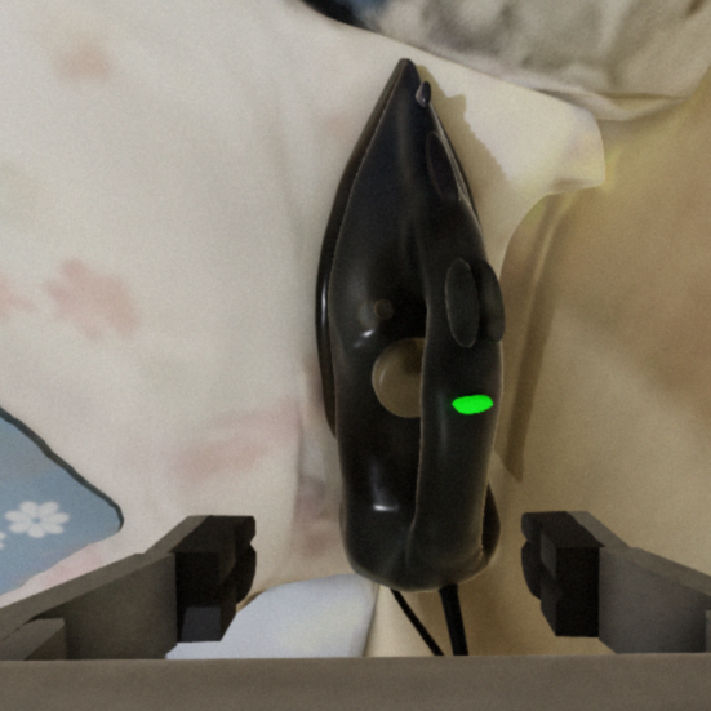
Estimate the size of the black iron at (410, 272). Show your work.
Real size ~ 27.0 cm
Endpoints: (410, 60), (410, 592)
Apparent size = 592 - 60 = 532 px
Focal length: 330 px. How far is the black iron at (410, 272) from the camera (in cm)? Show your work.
Depth = focal length * real size / apparent size = 330 * 27.0 / 532 = 16.7 cm
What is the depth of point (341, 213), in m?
0.180
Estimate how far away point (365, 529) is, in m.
0.206
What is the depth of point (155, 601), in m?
0.061
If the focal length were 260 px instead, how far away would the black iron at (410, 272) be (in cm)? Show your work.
Depth = focal length * real size / apparent size = 260 * 27.0 / 532 = 13.2 cm
